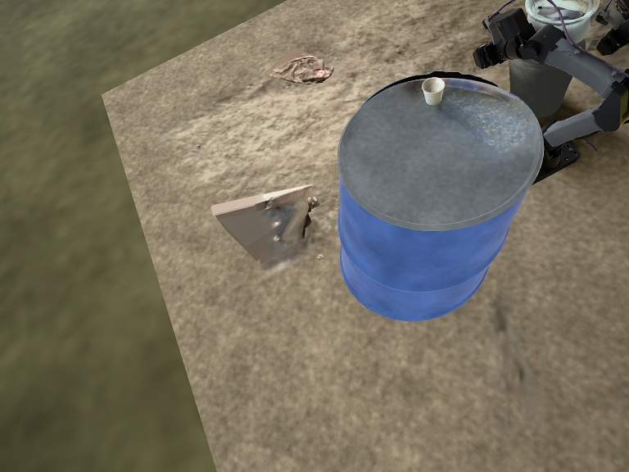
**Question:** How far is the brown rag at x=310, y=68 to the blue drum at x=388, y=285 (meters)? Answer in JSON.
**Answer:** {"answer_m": 1.146}

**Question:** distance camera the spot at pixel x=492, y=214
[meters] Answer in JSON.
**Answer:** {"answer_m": 0.993}

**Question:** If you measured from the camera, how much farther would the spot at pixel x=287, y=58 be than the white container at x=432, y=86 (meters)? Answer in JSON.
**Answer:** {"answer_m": 0.948}

